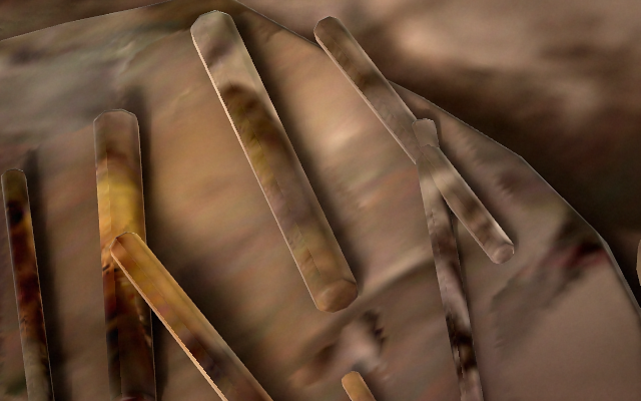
[INFO] pixel column 161, row 42/pixel column 509, row 348 farther from lens: pixel column 161, row 42
[INFO] depth to pixel column 317, row 207 (centimetres): 57.9
[INFO] depth to pixel column 191, row 31 (centimetres): 62.0
[INFO] pixel column 472, row 12 camera range (centimetres): 60.5
[INFO] pixel column 268, row 319 depth value (centimetres): 57.8
[INFO] sensor-to-pixel column 322, row 40 distance (centimetres): 60.5
